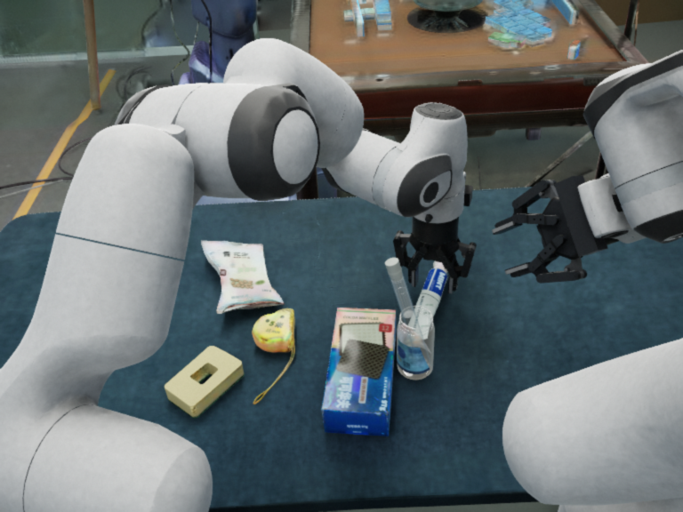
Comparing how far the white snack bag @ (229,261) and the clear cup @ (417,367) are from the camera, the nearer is the clear cup.
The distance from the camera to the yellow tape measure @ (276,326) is 117 cm.
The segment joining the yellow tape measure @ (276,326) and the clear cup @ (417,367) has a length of 24 cm.
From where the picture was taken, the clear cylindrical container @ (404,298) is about 104 cm away.
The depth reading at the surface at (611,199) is 80 cm.
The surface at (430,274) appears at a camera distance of 126 cm.
